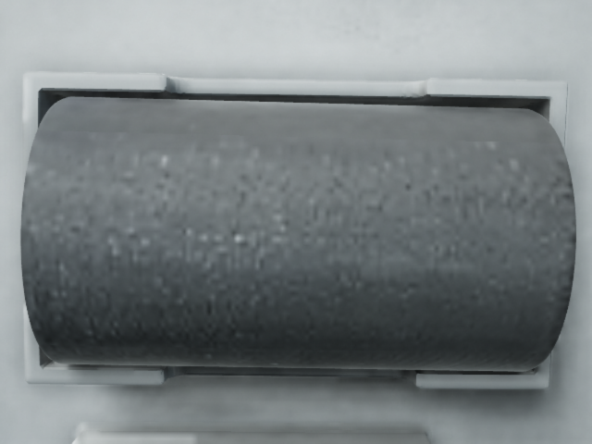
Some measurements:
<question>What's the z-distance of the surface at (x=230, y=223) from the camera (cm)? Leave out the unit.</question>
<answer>6.8</answer>
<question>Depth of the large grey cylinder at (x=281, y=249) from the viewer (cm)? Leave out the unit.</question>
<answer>6.8</answer>
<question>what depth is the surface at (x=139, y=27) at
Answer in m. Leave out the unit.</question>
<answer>0.098</answer>
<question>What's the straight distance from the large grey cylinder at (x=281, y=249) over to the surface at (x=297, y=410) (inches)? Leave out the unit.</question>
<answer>1.7</answer>
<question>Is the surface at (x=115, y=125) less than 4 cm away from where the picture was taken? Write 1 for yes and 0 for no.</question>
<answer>0</answer>
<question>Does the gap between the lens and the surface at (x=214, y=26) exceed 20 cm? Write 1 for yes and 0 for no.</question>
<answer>0</answer>
